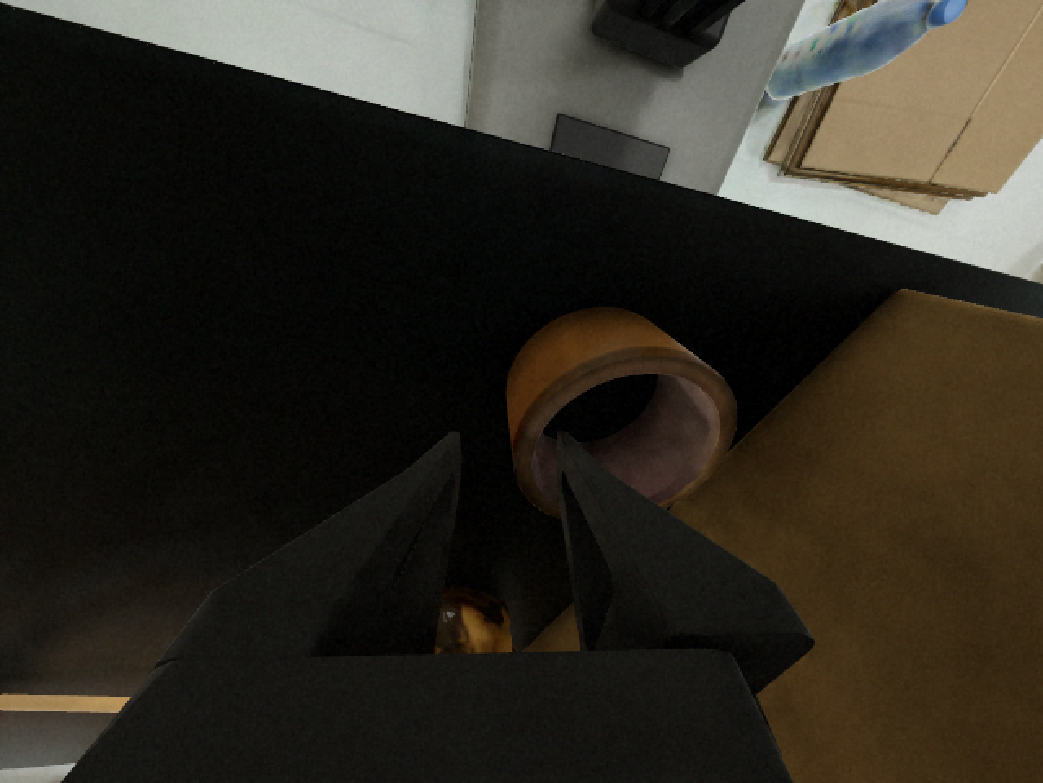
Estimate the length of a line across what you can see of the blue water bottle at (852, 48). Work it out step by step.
True span ≈ 10.3 cm
Edges: (839, 20), (865, 74)
Apparent span = √((865 − 839)² + (74 − 20)²) = 60 px
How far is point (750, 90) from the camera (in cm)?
49.3
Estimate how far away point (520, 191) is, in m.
0.109
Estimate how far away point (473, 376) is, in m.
0.145
